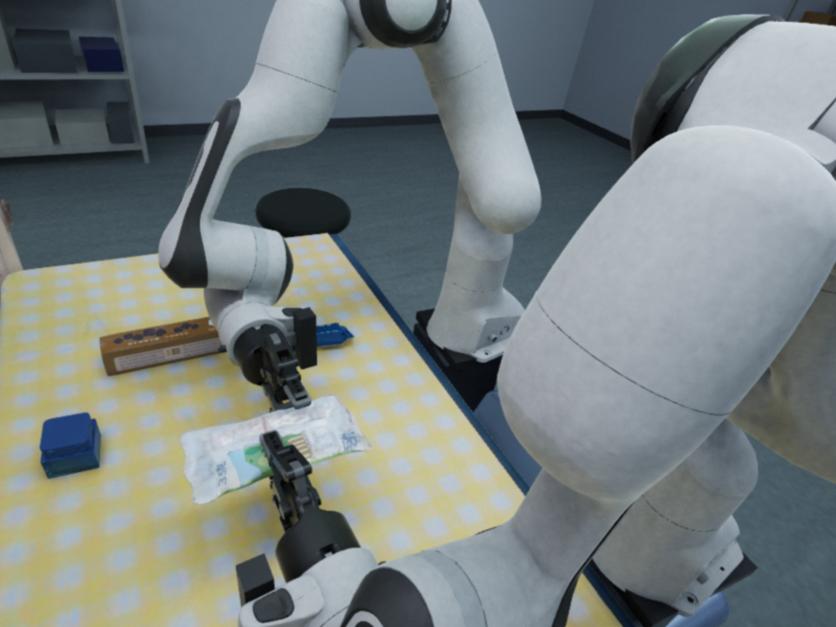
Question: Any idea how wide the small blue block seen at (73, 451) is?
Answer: To fit around the small blue block seen at (73, 451), the fingers should spread 8.3 cm.

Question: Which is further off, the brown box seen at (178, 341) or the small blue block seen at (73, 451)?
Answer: Comparing the brown box seen at (178, 341) with the small blue block seen at (73, 451), the object at greater depth is the brown box.

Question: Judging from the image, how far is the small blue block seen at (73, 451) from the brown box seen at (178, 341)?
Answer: The estimated distance from the brown box seen at (178, 341) to the small blue block seen at (73, 451) is 25.0 cm.

